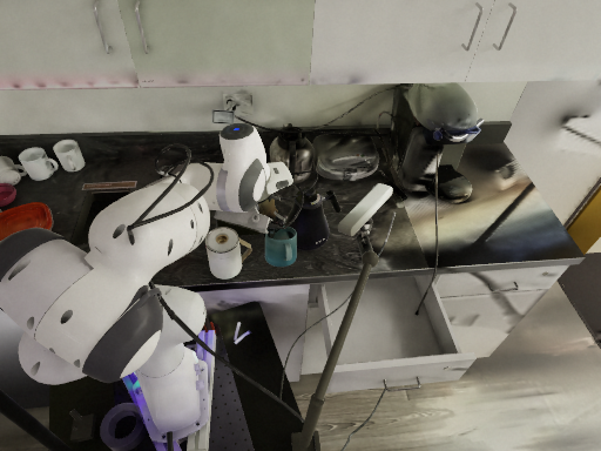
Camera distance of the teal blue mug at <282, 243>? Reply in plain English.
Its depth is about 1.03 m.
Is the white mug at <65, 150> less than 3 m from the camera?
yes
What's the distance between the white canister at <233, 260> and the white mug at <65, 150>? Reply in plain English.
Best guess: 0.83 m.
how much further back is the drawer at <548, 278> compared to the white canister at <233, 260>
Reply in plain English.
Roughly 0.27 m.
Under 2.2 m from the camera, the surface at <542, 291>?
yes
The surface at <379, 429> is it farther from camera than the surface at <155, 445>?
yes
